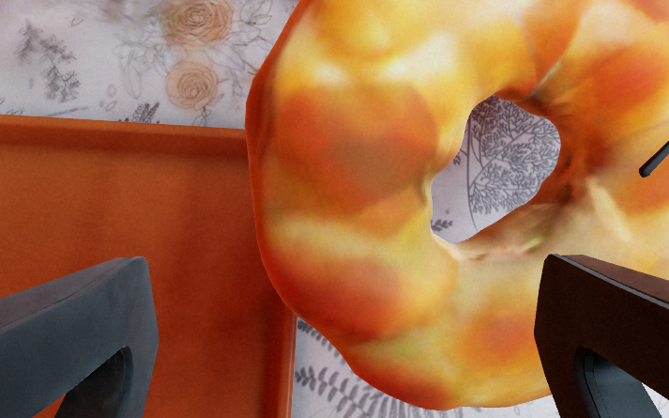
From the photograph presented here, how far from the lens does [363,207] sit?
107 mm

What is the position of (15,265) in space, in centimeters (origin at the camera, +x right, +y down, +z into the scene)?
(-14.4, 2.5, 27.0)

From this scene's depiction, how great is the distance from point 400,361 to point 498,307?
0.022 metres

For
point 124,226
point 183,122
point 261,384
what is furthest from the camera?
point 183,122

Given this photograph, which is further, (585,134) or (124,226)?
(124,226)

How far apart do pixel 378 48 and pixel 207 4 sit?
249mm

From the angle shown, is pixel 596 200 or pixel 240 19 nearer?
pixel 596 200

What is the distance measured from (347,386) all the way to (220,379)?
0.181 ft

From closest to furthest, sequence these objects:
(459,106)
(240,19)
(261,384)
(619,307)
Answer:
(619,307) → (459,106) → (261,384) → (240,19)

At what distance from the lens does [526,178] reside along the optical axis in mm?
298

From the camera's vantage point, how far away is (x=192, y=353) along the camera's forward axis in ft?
0.855

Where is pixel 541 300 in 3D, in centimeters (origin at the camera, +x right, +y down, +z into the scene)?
(2.9, 1.3, 8.2)

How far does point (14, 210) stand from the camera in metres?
0.278

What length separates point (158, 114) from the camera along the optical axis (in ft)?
0.986

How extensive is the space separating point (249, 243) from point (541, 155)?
0.504ft

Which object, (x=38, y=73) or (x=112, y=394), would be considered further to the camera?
(x=38, y=73)

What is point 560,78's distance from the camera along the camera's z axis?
11.6 centimetres

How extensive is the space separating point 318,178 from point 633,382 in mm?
58

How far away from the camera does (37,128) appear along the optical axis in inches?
11.03

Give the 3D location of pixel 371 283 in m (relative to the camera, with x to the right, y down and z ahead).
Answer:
(0.007, 0.014, 0.111)

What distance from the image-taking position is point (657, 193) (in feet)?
0.391

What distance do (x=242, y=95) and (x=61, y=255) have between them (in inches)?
4.57

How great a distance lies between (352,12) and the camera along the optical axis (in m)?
0.100
